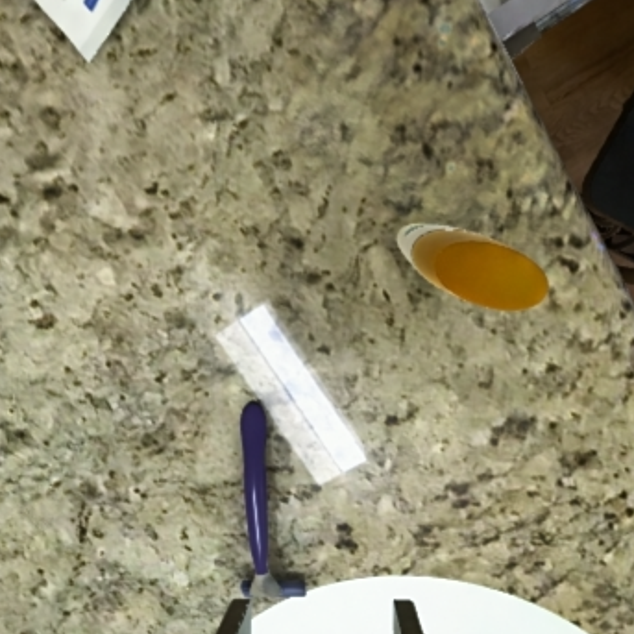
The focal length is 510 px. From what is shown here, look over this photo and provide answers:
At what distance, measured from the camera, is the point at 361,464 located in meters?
0.29

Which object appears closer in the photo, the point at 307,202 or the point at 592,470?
the point at 307,202

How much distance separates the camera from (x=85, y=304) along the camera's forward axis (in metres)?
0.28

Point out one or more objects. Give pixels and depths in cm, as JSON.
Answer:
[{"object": "purple razor", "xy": [254, 487], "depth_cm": 27.7}]

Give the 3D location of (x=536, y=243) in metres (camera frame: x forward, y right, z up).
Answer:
(0.258, 0.114, 0.038)

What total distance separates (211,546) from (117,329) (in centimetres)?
14.2

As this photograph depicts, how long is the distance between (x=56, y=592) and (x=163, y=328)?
0.19 meters

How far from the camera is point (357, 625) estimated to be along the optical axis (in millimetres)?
483

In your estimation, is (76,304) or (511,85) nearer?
(511,85)

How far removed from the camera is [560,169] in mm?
253

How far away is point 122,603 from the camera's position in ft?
1.05

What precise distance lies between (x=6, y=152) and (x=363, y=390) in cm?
22.4

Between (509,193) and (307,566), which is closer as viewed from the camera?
(509,193)

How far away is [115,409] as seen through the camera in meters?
0.29

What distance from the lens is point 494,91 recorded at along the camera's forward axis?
24.4 centimetres

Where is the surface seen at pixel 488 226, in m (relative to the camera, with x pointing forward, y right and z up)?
(0.258, 0.089, 0.047)

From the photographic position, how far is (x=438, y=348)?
0.27m

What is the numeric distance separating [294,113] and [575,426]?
0.23 meters
